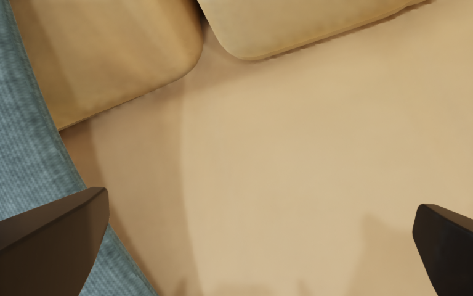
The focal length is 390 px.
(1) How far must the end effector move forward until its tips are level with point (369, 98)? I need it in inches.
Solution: Measured along the approach axis, the fingertips are short of point (369, 98) by 10.3 in.
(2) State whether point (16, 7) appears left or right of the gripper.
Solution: To bring the tool in line with point (16, 7), nudge it left.
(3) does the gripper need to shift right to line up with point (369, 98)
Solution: Yes.
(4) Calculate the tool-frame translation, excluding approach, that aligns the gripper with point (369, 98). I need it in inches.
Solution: The sideways and vertical offset from the gripper's axis to point (369, 98) is 4.5 in to the right and 1.0 in down.
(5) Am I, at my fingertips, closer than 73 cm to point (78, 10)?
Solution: Yes.
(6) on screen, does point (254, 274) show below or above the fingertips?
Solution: In the picture, point (254, 274) is below the fingertips.
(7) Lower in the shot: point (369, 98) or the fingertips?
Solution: In the shot, the fingertips appear lower than point (369, 98).
